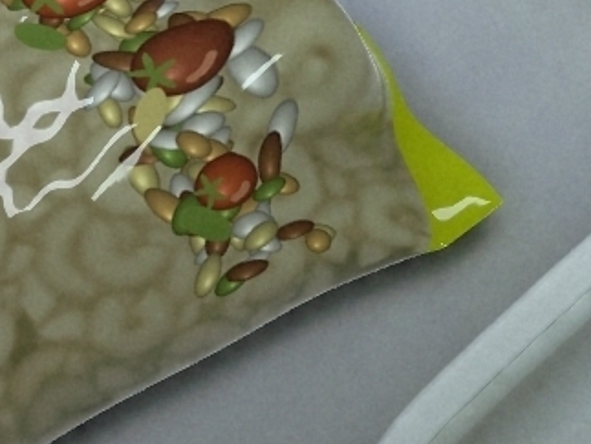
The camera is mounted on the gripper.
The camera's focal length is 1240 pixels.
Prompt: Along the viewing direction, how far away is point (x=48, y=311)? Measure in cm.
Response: Roughly 19.3 centimeters

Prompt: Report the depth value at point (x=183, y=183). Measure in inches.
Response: Roughly 7.7 inches

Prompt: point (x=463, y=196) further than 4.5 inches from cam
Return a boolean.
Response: True

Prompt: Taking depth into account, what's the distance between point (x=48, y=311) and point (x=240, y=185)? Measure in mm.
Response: Roughly 36 millimeters

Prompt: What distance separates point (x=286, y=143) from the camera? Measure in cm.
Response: Roughly 20.4 centimeters

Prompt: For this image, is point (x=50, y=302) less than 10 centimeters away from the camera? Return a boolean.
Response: False

